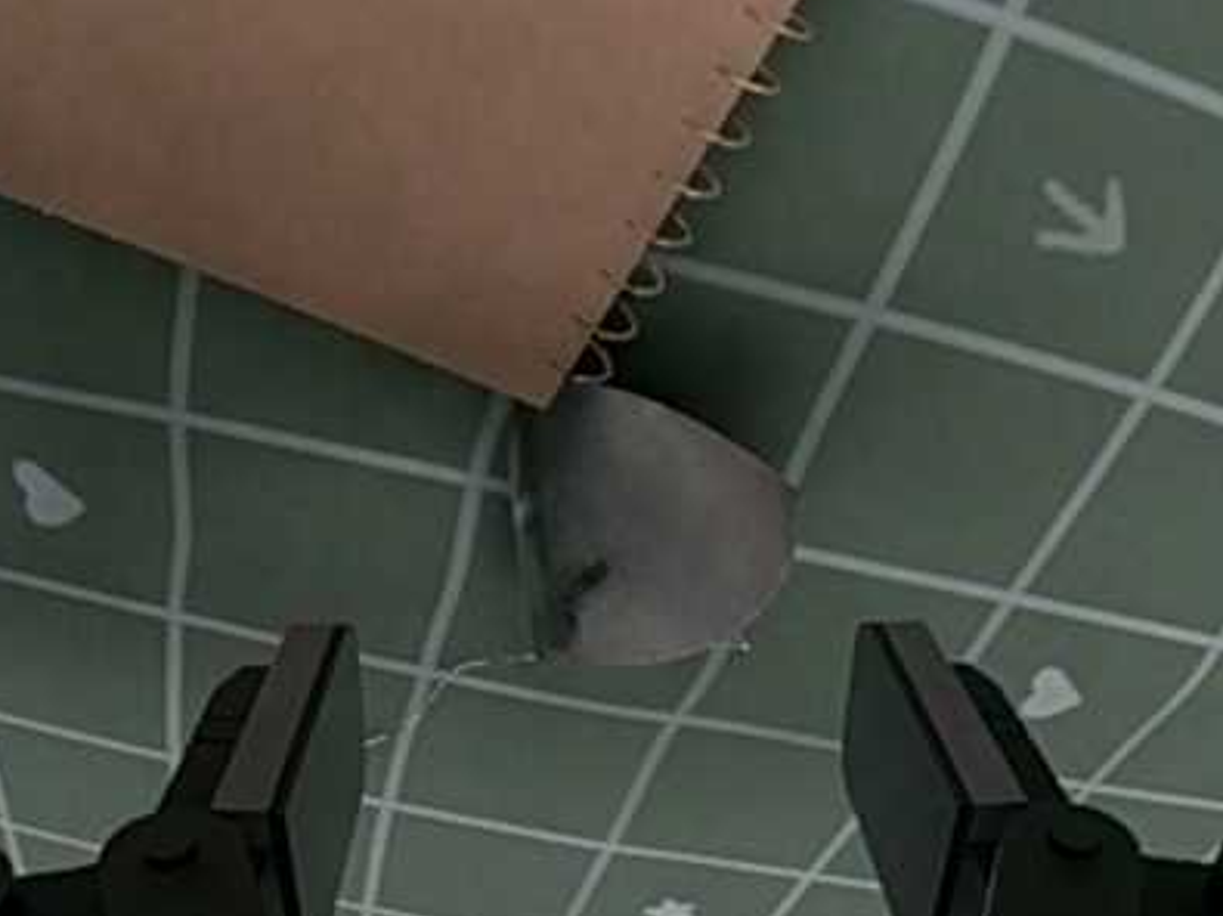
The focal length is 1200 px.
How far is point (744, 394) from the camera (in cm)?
17.6
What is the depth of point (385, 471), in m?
0.190
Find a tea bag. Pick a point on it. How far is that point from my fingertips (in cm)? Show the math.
Where the fingertips would meet: at (608, 707), depth ≈ 13.3 cm
Tea bag: at (661, 552), depth ≈ 16.0 cm
Forward = object depth - fingertip depth = 16.0 - 13.3 = 2.7 cm
Right of the fingertips ≈ 0.8 cm
Down from the fingertips ≈ -1.6 cm
Total distance = sqrt(forward^2 + right^2 + down^2) = sqrt(2.7^2 + 0.8^2 + (-1.6)^2) = 3.2 cm
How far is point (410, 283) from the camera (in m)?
0.156
